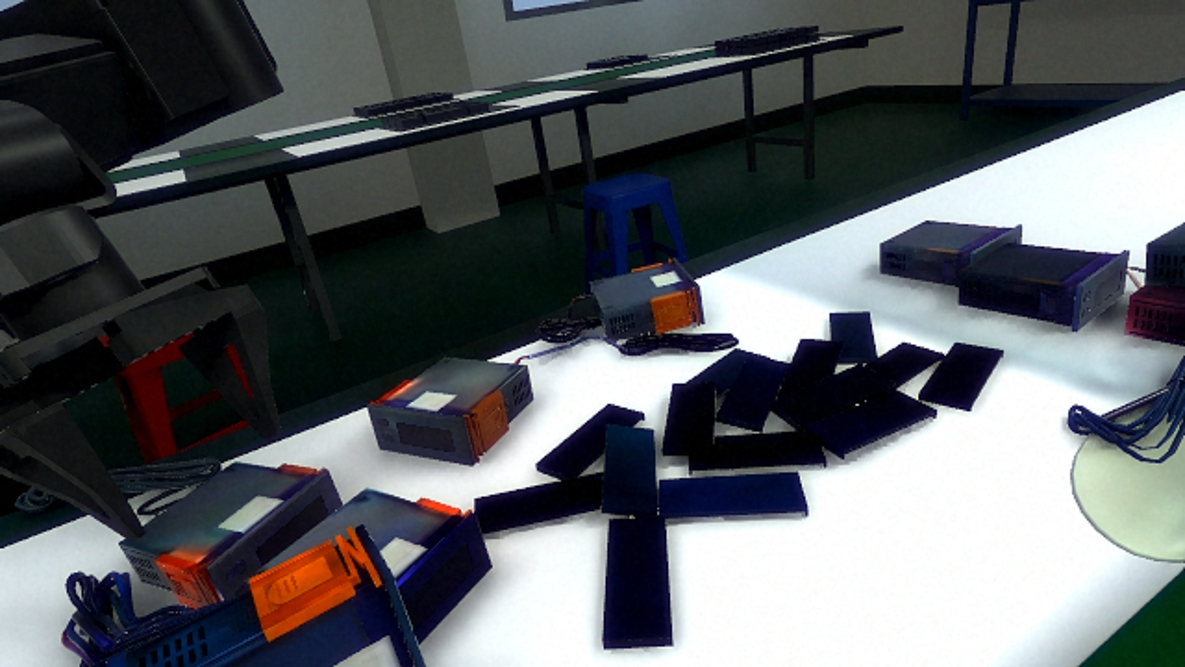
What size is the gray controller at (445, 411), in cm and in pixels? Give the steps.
Actual size ~ 9.8 cm
Edge pixels: (368, 414), (521, 410)
Size in the image = sqrt((521 - 368)**2 + (414 - 410)**2) = 153 px
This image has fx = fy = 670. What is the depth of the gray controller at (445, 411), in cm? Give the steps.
Depth = focal length * actual size / size in the image = 670 * 9.8 / 153 = 42.9 cm
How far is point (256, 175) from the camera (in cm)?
195.8
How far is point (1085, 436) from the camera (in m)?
0.35
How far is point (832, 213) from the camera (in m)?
0.75
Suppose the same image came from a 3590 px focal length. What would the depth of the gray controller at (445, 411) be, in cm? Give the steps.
Depth = focal length * actual size / size in the image = 3590 * 9.8 / 153 = 229.9 cm
